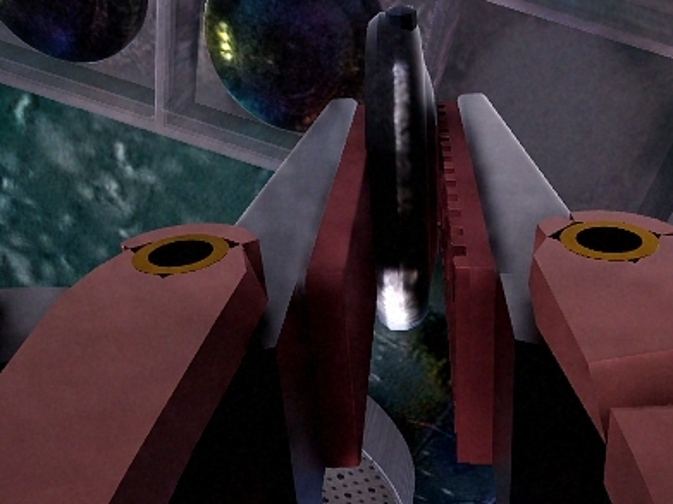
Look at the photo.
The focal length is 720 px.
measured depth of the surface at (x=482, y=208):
66 mm
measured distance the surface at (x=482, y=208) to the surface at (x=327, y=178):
18 mm
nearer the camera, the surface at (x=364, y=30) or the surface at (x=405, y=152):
the surface at (x=405, y=152)
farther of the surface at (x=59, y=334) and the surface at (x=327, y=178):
the surface at (x=327, y=178)
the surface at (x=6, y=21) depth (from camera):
191 mm
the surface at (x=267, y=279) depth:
54 mm
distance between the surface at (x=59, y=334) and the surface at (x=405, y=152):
53 mm
